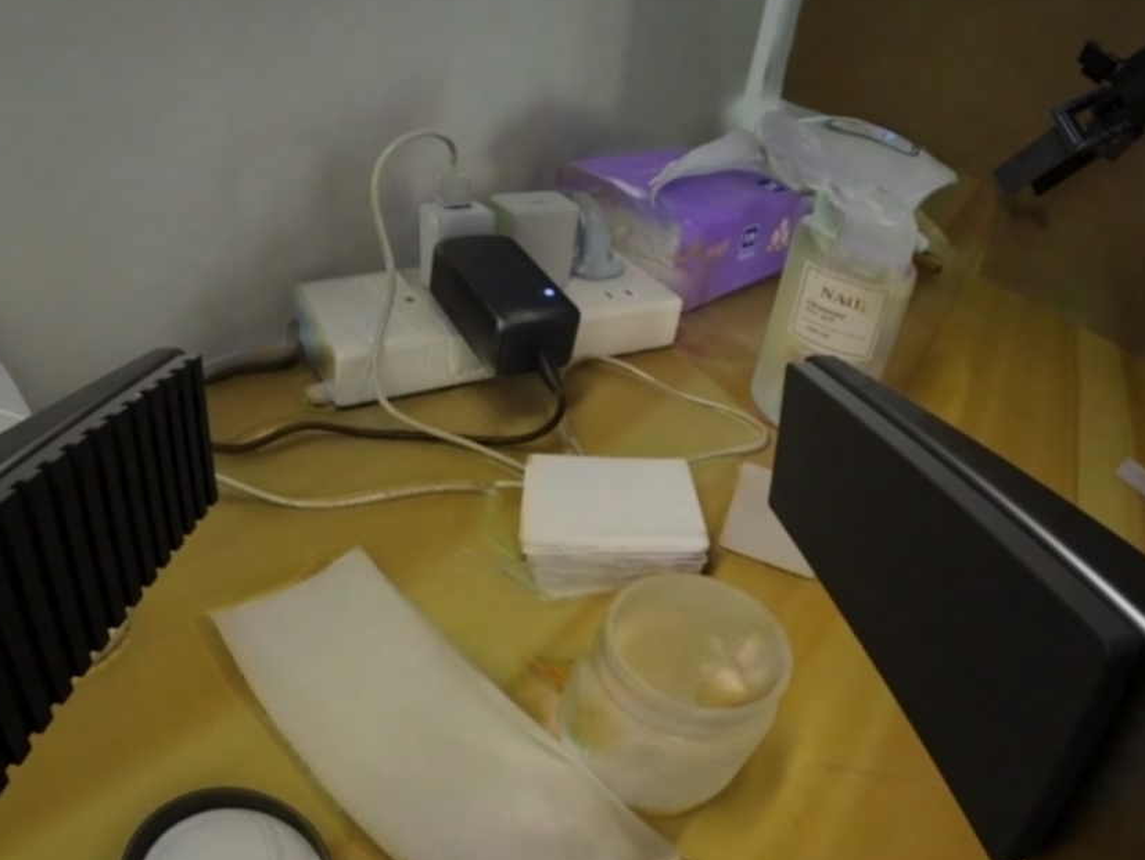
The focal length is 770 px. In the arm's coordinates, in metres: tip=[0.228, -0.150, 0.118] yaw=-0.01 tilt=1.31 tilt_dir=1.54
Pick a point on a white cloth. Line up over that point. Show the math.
White cloth: at (520, 817)
Where the gripper would land: (449, 787)
Offset right in the picture ≈ 0.016 m
Offset up in the picture ≈ -0.009 m
Picture right, in the arm's axes = (cos(yaw), sin(yaw)) = (cos(-0.01), sin(-0.01)) = (1.000, -0.010)
Picture up, in the arm's axes = (-sin(yaw), cos(yaw)) = (0.010, 1.000)
Move = offset right × picture right + offset up × picture up = 0.016 × (1.000, -0.010) + (-0.009) × (0.010, 1.000) = (0.016, -0.009) m
Goal = tip + move = (0.228, -0.150) + (0.016, -0.009) = (0.244, -0.159) m
Distance to move = √(0.016² + (-0.009)²) = 0.018 m
Lined up before moving (within 0.02 m)? 0.018 < 0.02, so yes
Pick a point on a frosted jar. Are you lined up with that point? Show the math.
Frosted jar: at (631, 692)
Where the gripper would land: (449, 787)
Offset right in the picture ≈ 0.039 m
Offset up in the picture ≈ 0.012 m
Picture right, in the arm's axes = (cos(yaw), sin(yaw)) = (cos(-0.01), sin(-0.01)) = (1.000, -0.010)
Picture up, in the arm's axes = (-sin(yaw), cos(yaw)) = (0.010, 1.000)
Move = offset right × picture right + offset up × picture up = 0.039 × (1.000, -0.010) + 0.012 × (0.010, 1.000) = (0.039, 0.012) m
Goal = tip + move = (0.228, -0.150) + (0.039, 0.012) = (0.267, -0.138) m
Distance to move = √(0.039² + 0.012²) = 0.041 m
Lined up (within 0.02 m)? 0.041 ≥ 0.02, so no
